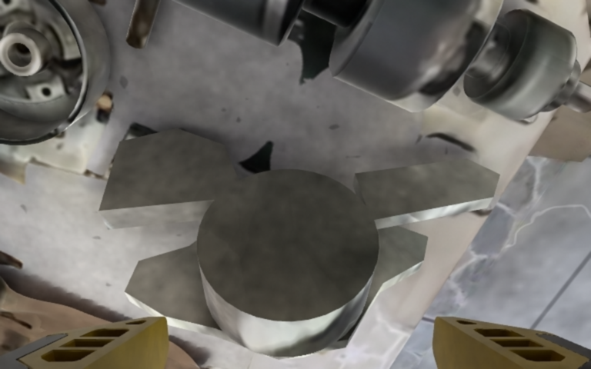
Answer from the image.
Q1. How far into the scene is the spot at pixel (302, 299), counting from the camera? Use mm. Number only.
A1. 174

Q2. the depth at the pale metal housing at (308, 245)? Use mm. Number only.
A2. 188

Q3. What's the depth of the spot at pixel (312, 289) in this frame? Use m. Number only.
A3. 0.177

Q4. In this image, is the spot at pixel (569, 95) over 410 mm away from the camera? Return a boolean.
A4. False

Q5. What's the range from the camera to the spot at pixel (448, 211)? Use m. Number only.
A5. 0.206

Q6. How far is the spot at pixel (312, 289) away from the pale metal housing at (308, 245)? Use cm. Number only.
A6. 1.9

